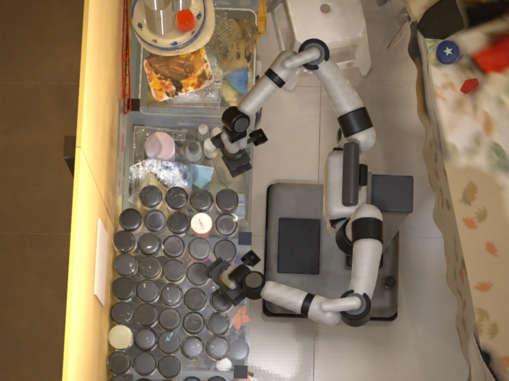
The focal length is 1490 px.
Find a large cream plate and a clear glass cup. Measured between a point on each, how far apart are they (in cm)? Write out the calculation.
Large cream plate: pixel (194, 46), depth: about 464.5 cm
Clear glass cup: pixel (154, 15), depth: about 446.1 cm
Difference in the image plane: about 13.5 cm
Depth difference = 464.5 - 446.1 = 18.4 cm
Distance = sqrt(difference in the image plane^2 + depth difference^2) = sqrt(13.5^2 + 18.4^2) = 22.8 cm
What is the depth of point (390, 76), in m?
5.683
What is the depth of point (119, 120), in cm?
455.2
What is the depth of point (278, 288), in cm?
405.6
